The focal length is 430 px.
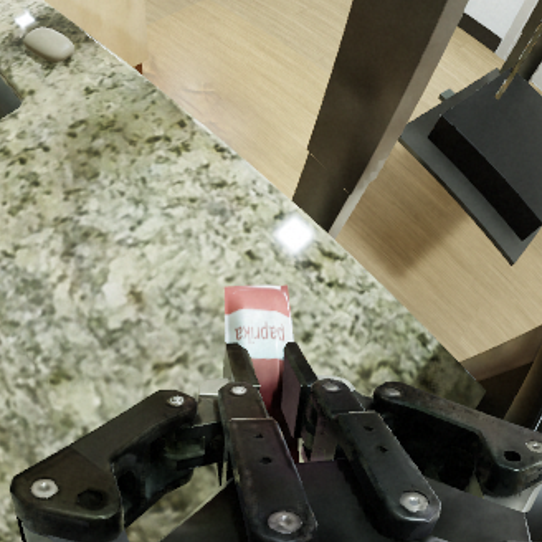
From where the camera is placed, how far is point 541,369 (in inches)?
8.28

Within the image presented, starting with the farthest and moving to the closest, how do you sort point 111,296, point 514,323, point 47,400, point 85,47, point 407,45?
point 514,323 > point 407,45 > point 85,47 > point 111,296 > point 47,400

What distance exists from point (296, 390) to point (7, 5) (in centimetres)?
47.7

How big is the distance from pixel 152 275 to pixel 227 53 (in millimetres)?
1549

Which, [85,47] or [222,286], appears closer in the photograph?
[222,286]

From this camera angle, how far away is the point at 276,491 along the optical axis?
7.4cm

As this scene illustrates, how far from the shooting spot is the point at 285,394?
15.2cm

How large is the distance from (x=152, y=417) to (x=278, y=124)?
55.89 inches

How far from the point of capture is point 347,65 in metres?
0.514

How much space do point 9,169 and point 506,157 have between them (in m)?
1.045

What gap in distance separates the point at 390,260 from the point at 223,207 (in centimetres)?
107.5

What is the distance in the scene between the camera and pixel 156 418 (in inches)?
3.98

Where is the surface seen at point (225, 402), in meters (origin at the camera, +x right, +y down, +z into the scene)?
(-0.011, 0.036, 0.113)

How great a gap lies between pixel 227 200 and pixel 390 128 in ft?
1.175

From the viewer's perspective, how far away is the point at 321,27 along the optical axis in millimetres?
1706

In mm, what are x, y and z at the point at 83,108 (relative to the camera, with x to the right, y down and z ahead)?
(-143, -126, 289)

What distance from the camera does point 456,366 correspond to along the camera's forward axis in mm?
257

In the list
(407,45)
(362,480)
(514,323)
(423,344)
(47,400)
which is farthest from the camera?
(514,323)

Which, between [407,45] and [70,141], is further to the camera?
[407,45]

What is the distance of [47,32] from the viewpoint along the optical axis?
0.987 feet

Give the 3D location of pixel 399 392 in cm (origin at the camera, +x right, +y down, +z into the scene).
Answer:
(4.0, 3.7, 12.5)

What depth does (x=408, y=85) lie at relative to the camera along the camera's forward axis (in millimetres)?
460

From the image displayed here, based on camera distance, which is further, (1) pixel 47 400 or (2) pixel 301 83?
(2) pixel 301 83
